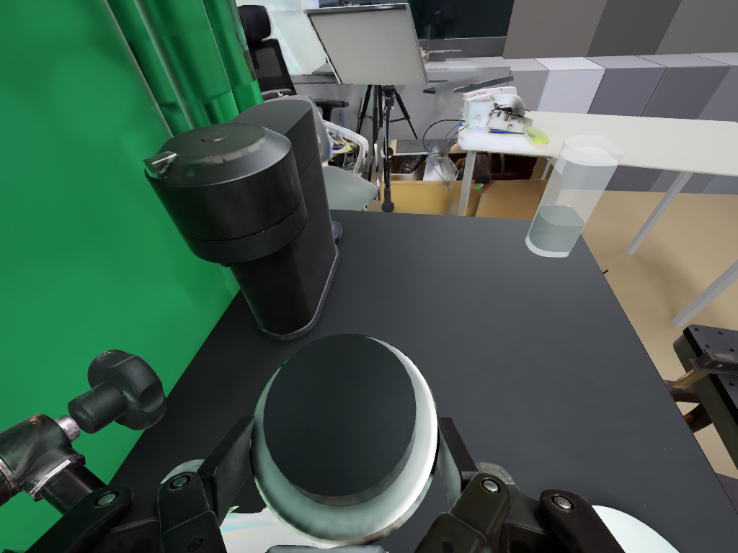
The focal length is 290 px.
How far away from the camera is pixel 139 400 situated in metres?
0.221

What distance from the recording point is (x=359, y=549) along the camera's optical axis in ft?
0.247

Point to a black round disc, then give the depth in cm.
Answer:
(311,464), 10.4 cm

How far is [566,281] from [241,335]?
1.964 ft

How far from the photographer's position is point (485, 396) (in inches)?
15.96

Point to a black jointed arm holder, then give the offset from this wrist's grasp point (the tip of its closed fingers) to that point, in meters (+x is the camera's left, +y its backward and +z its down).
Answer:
(62, 484), offset (0.172, -0.025, 0.051)

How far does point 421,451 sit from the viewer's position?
0.123m

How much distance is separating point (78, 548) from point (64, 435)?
17.1 centimetres

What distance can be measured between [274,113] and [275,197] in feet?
0.614

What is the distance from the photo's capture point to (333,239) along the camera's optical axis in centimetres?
59.0

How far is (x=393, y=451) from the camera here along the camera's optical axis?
10.6cm

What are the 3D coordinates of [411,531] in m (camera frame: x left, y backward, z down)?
(-0.044, -0.308, 0.268)

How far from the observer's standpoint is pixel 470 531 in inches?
2.85

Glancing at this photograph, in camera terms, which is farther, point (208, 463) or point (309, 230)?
point (309, 230)

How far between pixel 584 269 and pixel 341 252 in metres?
0.488

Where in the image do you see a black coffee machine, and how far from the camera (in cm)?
[262,217], 30.3 cm

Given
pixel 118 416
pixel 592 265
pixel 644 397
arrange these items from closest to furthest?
1. pixel 118 416
2. pixel 644 397
3. pixel 592 265

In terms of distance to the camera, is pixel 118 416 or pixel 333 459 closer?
pixel 333 459

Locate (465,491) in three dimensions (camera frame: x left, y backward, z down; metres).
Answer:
(-0.029, -0.089, 0.065)

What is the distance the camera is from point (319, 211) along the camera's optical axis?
49.4 cm
